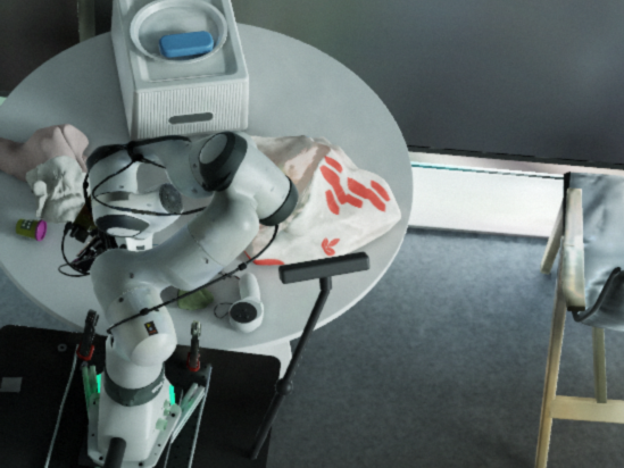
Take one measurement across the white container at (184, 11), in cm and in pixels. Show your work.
True size ≈ 22.5 cm
Edges: (130, 30), (227, 30)
Size in pixels = 227 - 130 = 97 px
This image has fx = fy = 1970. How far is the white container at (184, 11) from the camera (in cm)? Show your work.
Depth = focal length × true size / size in pixels = 1970 × 22.5 / 97 = 457.0 cm
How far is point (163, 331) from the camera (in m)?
3.661
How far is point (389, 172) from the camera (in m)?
4.618
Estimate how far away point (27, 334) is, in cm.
415.9
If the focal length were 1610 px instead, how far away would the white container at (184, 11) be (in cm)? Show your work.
Depth = focal length × true size / size in pixels = 1610 × 22.5 / 97 = 373.5 cm
